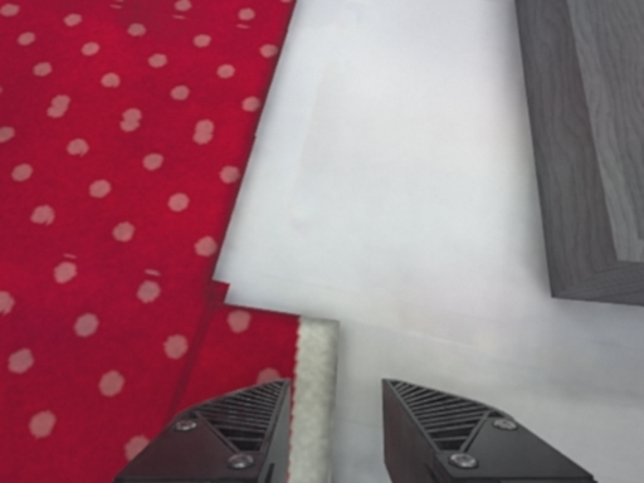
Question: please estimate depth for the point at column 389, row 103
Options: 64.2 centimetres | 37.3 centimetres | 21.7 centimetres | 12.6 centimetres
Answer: 21.7 centimetres

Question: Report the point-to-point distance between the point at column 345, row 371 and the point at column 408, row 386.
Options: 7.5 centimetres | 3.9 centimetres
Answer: 3.9 centimetres

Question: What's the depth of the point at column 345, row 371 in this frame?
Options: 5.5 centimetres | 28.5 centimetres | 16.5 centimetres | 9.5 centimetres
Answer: 16.5 centimetres

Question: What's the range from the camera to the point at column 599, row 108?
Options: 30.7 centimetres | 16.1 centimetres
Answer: 16.1 centimetres

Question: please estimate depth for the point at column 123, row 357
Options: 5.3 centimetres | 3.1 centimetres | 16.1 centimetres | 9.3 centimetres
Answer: 16.1 centimetres

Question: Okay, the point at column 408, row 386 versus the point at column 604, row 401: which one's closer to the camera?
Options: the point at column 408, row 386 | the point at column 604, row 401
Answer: the point at column 408, row 386

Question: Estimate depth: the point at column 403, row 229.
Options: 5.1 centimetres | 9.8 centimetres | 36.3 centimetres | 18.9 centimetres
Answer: 18.9 centimetres

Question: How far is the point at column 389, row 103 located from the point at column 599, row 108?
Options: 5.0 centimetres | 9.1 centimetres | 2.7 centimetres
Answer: 9.1 centimetres

